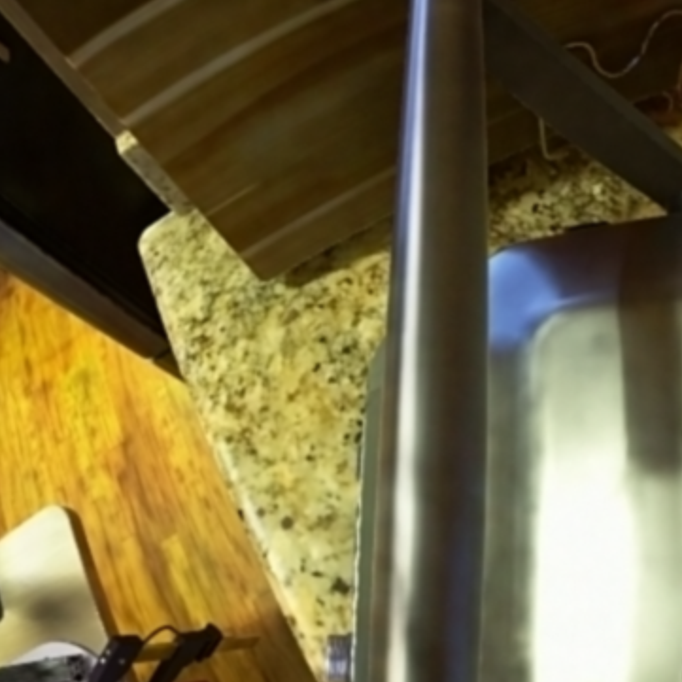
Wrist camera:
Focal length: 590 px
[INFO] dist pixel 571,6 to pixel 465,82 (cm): 25.8
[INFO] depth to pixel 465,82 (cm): 12.9
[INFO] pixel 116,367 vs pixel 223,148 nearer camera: pixel 223,148
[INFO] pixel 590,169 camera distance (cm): 42.1
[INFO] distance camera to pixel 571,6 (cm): 30.9
